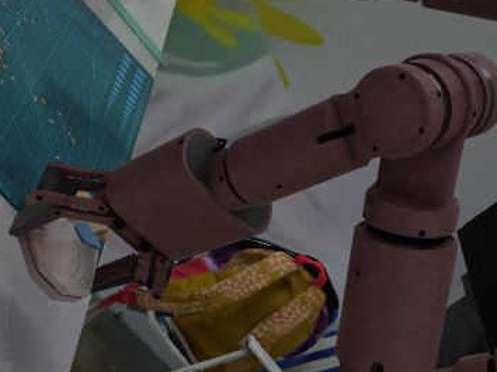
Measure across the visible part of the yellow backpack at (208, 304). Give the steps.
True size: about 57.5 cm
Edges: (91, 309), (325, 300)
Size in pixels = sqrt((325 - 91)^2 + (309 - 300)^2) = 234 px
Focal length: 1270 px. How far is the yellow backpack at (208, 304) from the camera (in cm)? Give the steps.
Depth = focal length * true size / size in pixels = 1270 * 57.5 / 234 = 312.1 cm
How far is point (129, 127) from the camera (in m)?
1.498
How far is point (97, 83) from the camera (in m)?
1.502
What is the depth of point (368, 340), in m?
0.829
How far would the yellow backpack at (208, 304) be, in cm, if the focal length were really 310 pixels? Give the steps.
Depth = focal length * true size / size in pixels = 310 * 57.5 / 234 = 76.2 cm
